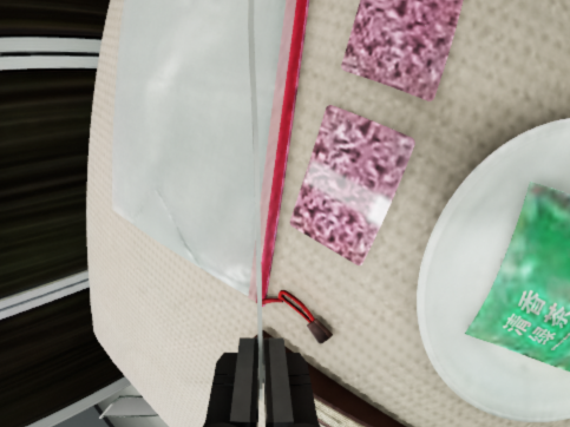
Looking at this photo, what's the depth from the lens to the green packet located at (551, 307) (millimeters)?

122

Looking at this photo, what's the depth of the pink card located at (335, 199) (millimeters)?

202

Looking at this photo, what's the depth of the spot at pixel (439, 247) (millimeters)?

156

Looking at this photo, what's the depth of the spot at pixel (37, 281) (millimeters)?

626

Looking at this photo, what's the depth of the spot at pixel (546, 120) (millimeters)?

124

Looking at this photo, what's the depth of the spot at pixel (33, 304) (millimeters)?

615

